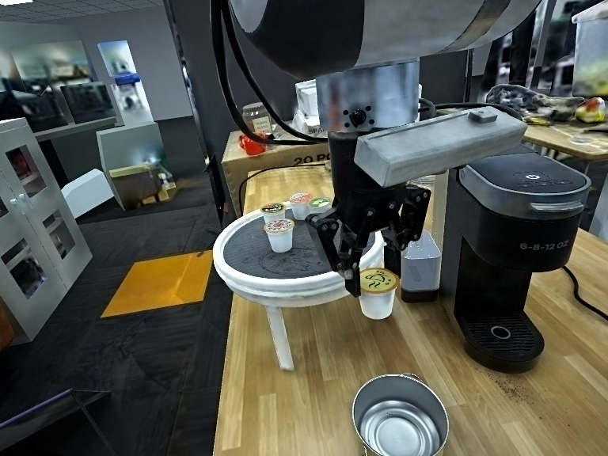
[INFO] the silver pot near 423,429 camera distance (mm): 466
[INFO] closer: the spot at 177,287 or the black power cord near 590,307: black power cord near 590,307
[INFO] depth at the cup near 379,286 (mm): 362
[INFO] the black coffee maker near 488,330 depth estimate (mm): 572
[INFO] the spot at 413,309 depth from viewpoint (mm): 677
